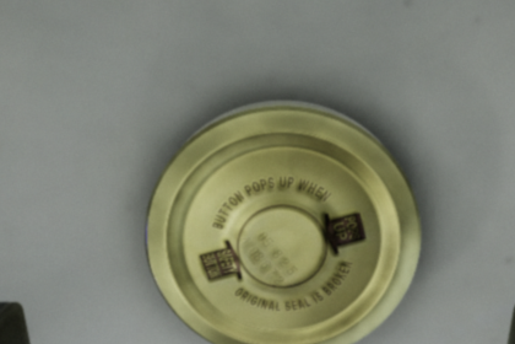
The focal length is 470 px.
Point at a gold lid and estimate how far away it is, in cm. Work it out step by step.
Location: (302, 219)
Opposite edges: (188, 138), (376, 327)
Size in the image = sqrt((376 - 188)^2 + (327 - 138)^2) = 267 px
Physical size ≈ 6.5 cm
Depth = focal length * physical size / size in the image = 470 * 6.5 / 267 = 11.4 cm
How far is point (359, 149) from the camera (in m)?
0.102
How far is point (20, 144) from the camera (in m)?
0.113
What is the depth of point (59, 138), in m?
0.113
